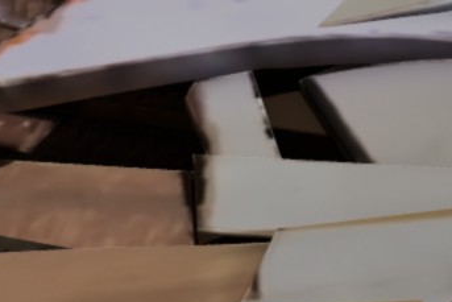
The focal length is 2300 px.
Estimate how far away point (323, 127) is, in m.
0.649
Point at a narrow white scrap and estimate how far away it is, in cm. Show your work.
Location: (216, 123)
Edges: (196, 133), (264, 110)
Size in the image = √((264 − 196)² + (133 − 110)²) = 72 px
Physical size ≈ 2.1 cm
Distance = focal length × physical size ÷ size in the image = 2300 × 2.1 ÷ 72 = 67.1 cm
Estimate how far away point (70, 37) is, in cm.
66.9
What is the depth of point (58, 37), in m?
0.669
